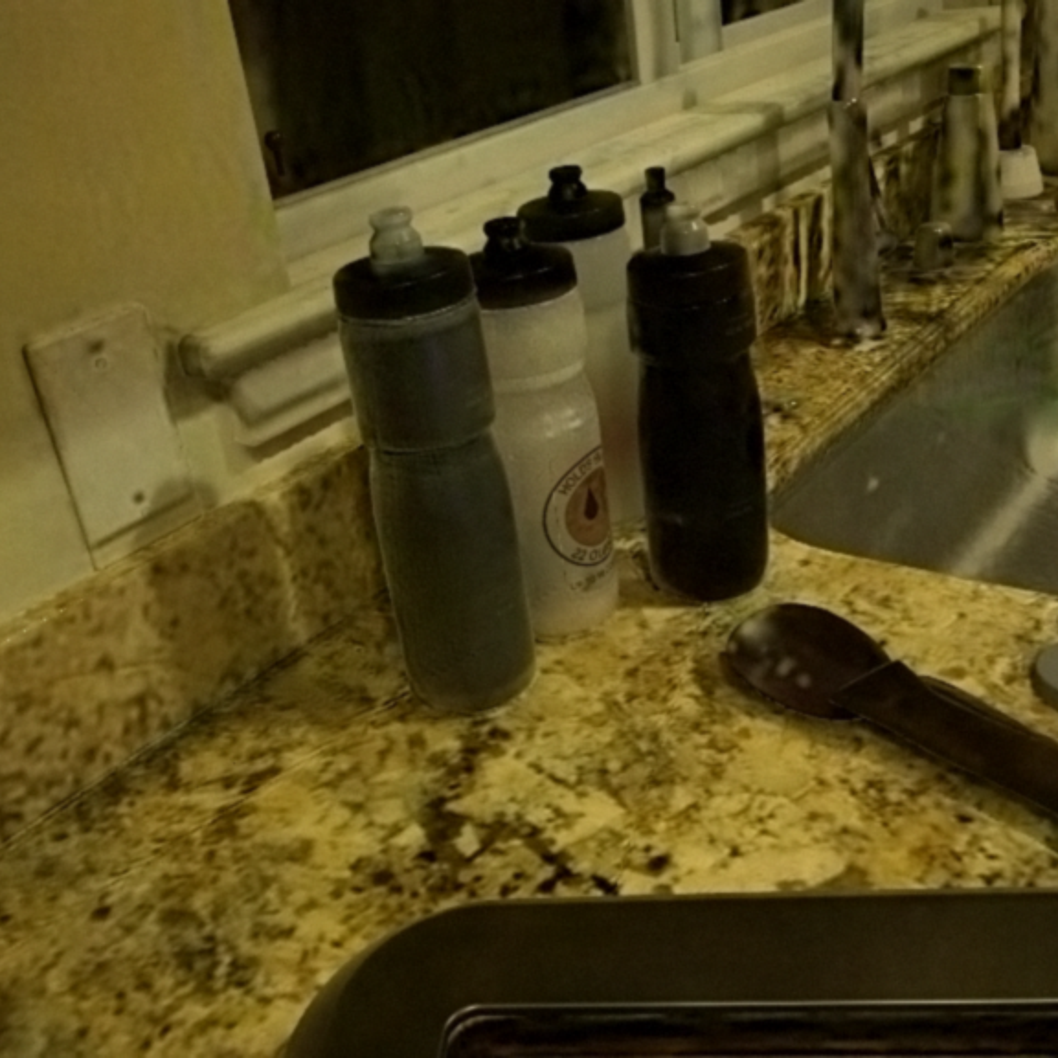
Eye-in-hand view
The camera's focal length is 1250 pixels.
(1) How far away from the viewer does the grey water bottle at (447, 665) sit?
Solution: approximately 651mm
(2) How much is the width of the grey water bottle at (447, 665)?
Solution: approximately 71mm
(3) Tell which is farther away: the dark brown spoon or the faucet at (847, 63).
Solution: the faucet
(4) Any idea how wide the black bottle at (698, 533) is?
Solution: approximately 71mm
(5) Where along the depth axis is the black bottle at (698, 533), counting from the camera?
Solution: approximately 712mm
